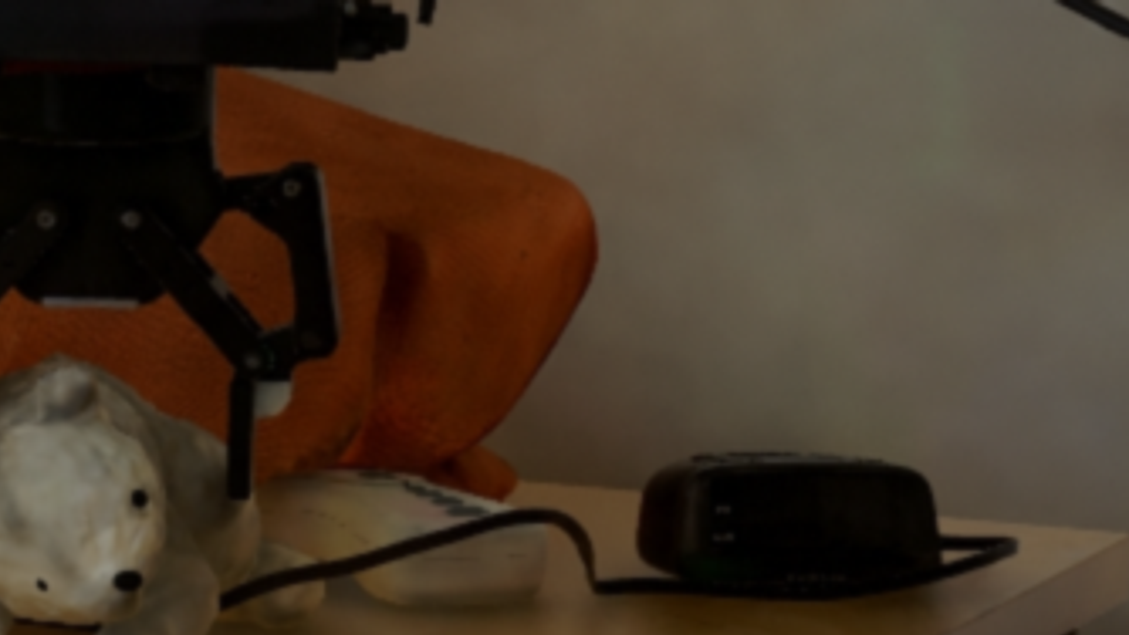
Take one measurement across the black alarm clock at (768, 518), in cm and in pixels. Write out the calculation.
Actual span ≈ 10.2 cm
Edges: (639, 518), (936, 518)
Apparent span = 936 - 639 = 297 px
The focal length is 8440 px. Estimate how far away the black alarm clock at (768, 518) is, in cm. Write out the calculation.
Depth = focal length · actual span / apparent span = 8440 · 10.2 / 297 = 289.9 cm
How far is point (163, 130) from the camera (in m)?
2.576
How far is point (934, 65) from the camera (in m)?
3.091
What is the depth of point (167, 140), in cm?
258.1
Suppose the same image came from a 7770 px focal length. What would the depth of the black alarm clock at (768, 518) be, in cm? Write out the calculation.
Depth = focal length · actual span / apparent span = 7770 · 10.2 / 297 = 266.8 cm
